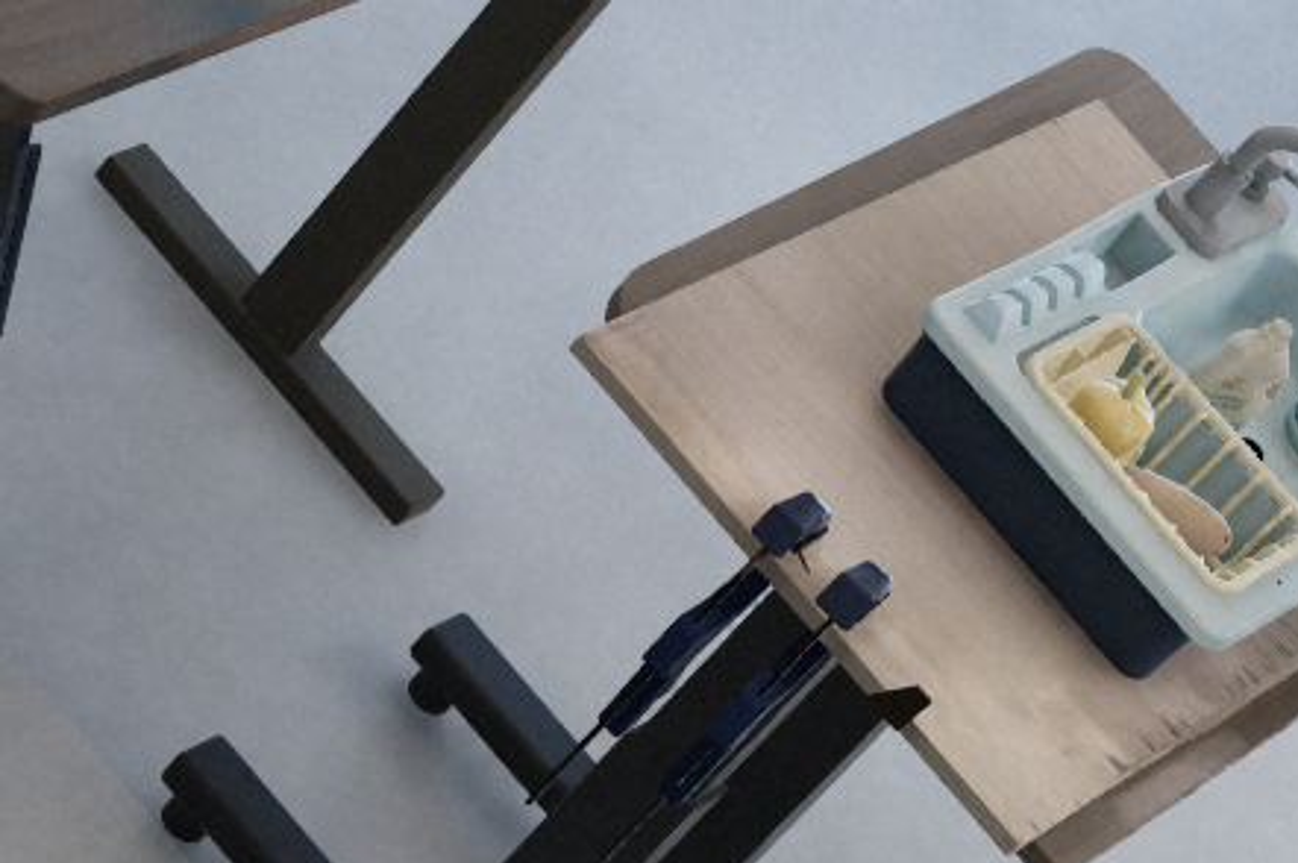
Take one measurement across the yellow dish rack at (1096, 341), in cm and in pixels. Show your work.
Real span ≈ 18.4 cm
Edge pixels: (1066, 334), (1272, 569)
Span in pixels = √((1272 − 1066)² + (569 − 334)²) = 313 px
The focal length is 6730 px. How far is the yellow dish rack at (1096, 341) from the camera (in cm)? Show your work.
Distance = focal length × real span ÷ span in pixels = 6730 × 18.4 ÷ 313 = 395.6 cm
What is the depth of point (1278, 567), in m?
3.955
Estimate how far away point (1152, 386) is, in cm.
400.9
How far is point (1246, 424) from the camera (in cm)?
409.7
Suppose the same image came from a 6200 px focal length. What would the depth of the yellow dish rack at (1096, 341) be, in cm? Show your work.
Distance = focal length × real span ÷ span in pixels = 6200 × 18.4 ÷ 313 = 364.5 cm
